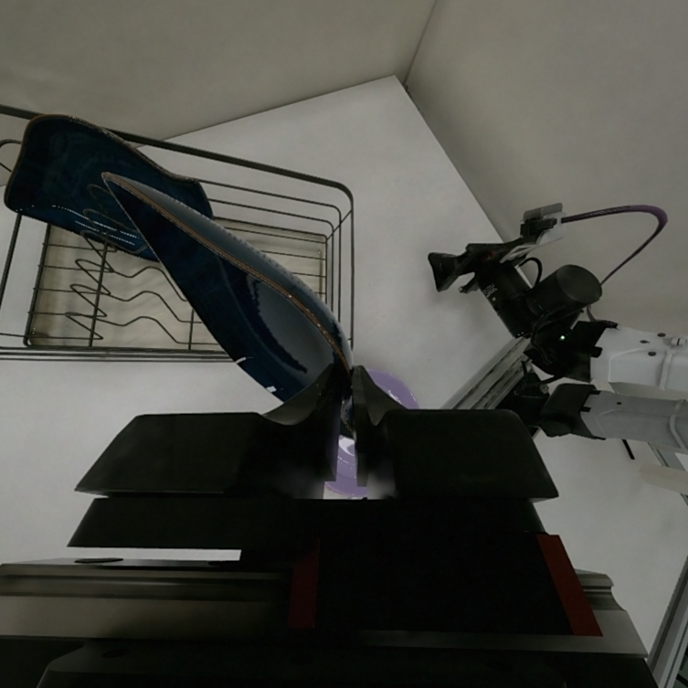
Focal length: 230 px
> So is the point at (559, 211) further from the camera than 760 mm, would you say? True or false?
false
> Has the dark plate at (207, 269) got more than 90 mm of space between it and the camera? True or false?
true
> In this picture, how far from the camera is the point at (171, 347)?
Looks like 362 mm.
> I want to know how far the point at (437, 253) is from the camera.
Roughly 424 mm from the viewpoint.
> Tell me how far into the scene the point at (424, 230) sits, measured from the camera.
Its depth is about 532 mm.
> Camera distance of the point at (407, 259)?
Looks like 508 mm.
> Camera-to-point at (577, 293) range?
About 275 mm from the camera.
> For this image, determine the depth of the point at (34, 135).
Approximately 224 mm.
